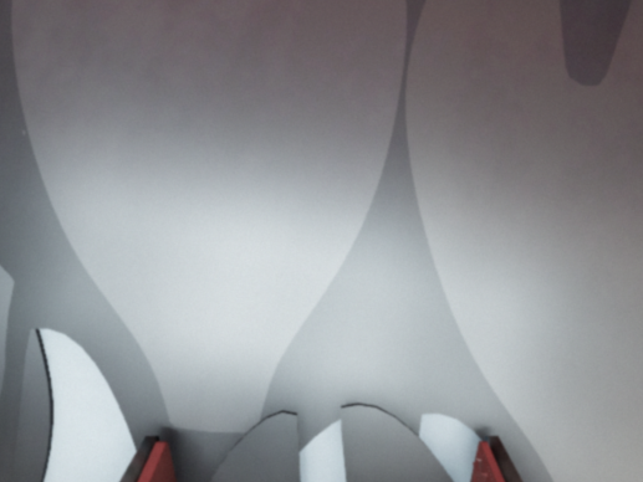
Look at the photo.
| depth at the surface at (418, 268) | 12.0cm |
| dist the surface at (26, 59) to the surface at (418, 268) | 13.3cm |
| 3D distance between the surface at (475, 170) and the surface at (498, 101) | 2.2cm |
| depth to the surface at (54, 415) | 12.1cm |
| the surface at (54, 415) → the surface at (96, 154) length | 7.9cm |
